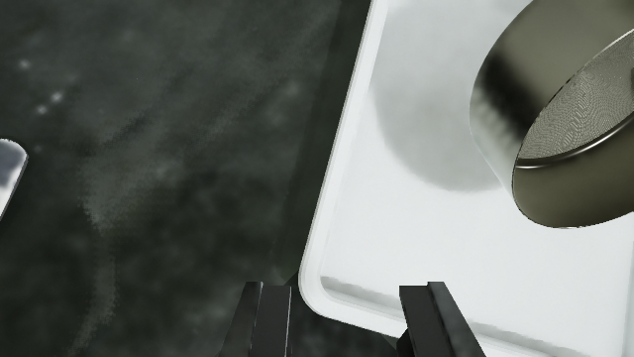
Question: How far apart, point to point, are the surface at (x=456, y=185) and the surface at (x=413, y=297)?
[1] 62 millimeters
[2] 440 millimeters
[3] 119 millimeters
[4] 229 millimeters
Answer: [4] 229 millimeters

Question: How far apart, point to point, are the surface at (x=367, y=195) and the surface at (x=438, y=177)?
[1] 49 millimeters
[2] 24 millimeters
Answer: [1] 49 millimeters

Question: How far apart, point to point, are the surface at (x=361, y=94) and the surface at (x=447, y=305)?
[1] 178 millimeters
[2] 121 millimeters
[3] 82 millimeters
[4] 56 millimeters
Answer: [1] 178 millimeters

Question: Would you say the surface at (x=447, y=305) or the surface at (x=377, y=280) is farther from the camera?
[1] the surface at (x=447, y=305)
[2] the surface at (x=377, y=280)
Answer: [2] the surface at (x=377, y=280)

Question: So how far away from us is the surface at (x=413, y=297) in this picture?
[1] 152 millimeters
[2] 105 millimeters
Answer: [1] 152 millimeters

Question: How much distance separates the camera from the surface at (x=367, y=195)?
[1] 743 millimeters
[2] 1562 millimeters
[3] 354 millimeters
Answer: [3] 354 millimeters

